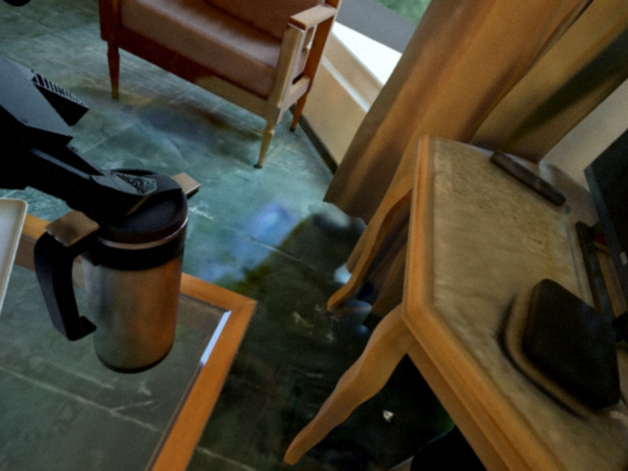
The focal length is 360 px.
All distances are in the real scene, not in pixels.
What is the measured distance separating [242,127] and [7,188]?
5.330ft

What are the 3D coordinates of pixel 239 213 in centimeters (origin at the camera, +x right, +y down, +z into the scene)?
(-27.6, -8.1, 138.4)

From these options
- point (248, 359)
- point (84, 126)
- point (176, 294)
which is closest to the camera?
point (176, 294)

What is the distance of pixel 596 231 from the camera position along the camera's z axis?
0.634 meters

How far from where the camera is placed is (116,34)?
1.422 meters

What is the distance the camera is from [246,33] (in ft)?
4.828

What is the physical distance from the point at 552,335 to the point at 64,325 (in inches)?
20.88

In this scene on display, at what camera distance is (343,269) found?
135.4cm

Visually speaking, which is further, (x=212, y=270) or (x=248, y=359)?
(x=212, y=270)

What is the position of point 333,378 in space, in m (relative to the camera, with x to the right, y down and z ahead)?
(0.059, 0.414, 1.044)

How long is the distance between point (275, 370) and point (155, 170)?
0.877m

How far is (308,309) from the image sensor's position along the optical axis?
3.878 ft

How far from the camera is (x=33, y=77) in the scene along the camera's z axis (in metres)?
0.318

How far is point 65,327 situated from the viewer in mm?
397

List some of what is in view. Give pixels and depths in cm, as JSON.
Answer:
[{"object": "dark remote control", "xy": [513, 168], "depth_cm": 73.1}, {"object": "armchair", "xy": [223, 54], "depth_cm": 135.6}, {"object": "steel pitcher", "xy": [142, 292], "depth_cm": 41.6}]

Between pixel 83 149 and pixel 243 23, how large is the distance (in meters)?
0.804

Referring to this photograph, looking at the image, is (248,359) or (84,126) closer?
(248,359)

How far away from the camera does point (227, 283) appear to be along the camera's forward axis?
1.157m
